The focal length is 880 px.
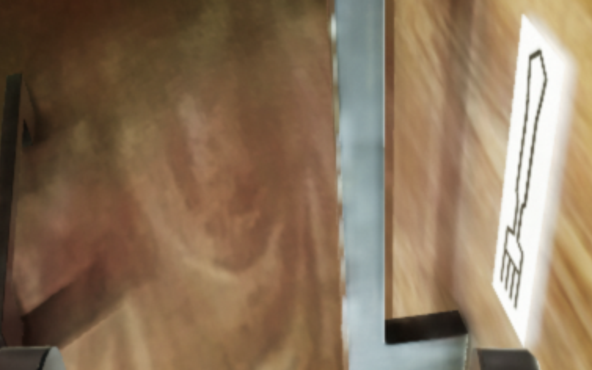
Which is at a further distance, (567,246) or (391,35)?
(391,35)

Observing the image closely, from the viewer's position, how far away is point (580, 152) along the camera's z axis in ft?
0.492

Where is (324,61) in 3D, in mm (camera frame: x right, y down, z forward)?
(20, -85, 607)

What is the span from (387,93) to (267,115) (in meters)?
0.080

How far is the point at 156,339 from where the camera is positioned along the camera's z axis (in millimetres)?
424

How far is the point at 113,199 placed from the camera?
506 mm

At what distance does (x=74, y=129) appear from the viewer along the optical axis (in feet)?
1.846

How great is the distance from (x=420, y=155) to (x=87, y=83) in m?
0.390

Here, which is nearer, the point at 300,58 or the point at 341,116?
the point at 341,116

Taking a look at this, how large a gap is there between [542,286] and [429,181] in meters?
0.081

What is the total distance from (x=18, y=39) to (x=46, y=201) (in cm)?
19.6

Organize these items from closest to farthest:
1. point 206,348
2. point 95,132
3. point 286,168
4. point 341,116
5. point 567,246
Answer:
point 567,246 → point 341,116 → point 206,348 → point 286,168 → point 95,132

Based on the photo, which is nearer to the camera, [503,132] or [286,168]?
[503,132]

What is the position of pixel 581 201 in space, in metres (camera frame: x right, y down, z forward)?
(0.050, 0.003, 0.152)

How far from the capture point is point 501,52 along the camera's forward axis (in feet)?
0.589

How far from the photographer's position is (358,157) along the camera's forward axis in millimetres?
192

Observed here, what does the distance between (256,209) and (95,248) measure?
0.090 meters

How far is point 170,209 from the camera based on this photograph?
0.497 meters

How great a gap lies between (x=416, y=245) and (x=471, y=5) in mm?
110

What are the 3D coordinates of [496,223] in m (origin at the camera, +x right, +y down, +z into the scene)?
(0.046, 0.009, 0.201)

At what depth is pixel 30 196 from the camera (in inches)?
20.20

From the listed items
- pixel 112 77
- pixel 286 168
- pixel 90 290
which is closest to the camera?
pixel 90 290

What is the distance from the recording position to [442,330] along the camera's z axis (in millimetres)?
239
